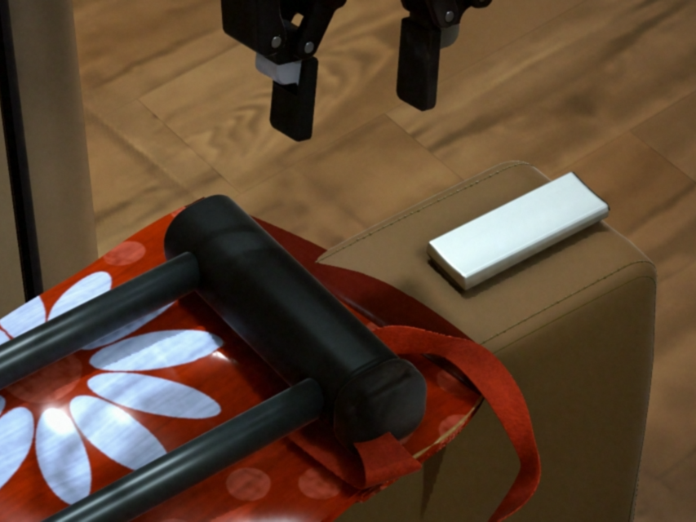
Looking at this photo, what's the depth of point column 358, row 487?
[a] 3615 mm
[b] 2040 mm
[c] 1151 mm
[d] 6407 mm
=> c
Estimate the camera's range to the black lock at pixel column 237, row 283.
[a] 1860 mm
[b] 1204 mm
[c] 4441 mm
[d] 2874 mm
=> b
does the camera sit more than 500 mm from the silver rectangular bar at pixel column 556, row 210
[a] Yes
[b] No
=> a
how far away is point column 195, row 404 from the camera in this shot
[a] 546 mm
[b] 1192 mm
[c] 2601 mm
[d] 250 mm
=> b
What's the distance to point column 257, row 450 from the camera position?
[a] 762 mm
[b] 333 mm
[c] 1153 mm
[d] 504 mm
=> c
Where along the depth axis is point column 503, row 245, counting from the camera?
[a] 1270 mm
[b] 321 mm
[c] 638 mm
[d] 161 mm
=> a
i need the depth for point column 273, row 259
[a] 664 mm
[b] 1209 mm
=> b
